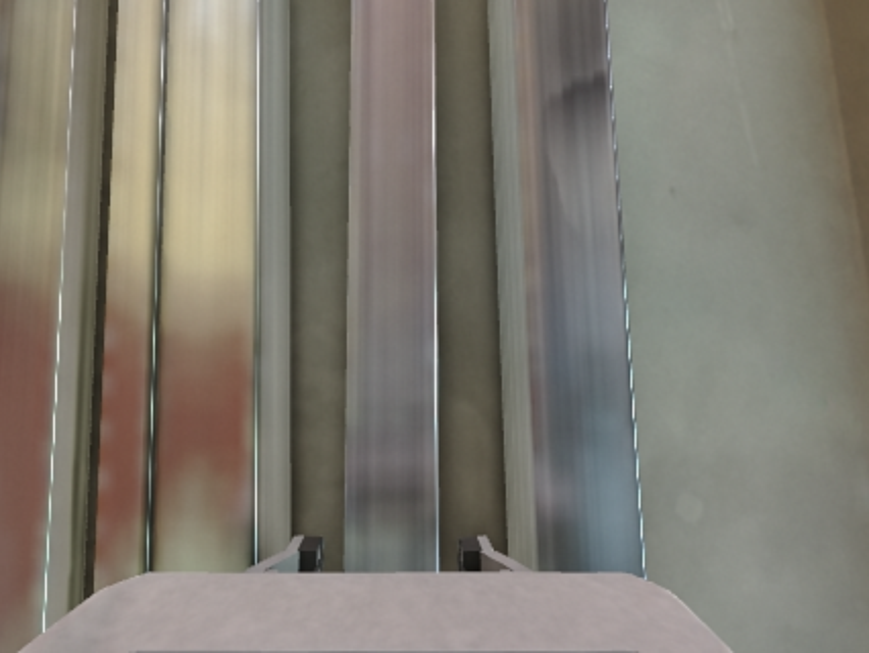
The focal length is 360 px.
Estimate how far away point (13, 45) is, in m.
0.214
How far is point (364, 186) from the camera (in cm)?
20.7
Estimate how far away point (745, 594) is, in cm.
21.2
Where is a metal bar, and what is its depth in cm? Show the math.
Location: (372, 545)
Edge pixels: (347, 286), (436, 286)
Span in pixels = 436 − 347 = 89 px
Physical span ≈ 5.0 cm
Depth = focal length × physical span ÷ span in pixels = 360 × 5.0 ÷ 89 = 20.2 cm
